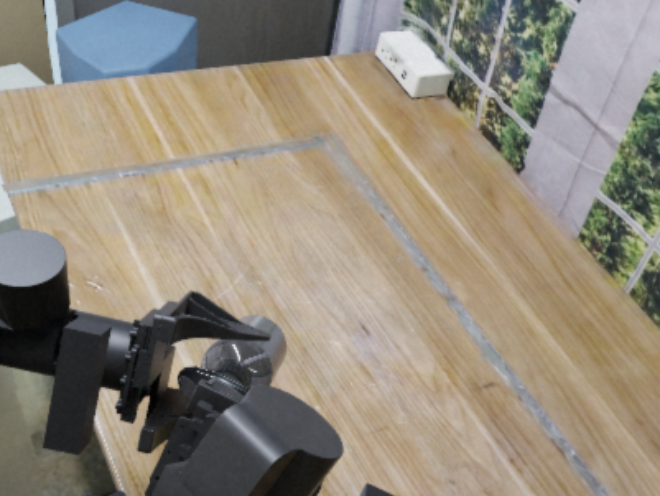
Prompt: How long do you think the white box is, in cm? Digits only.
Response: 15

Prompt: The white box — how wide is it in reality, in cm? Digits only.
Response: 8

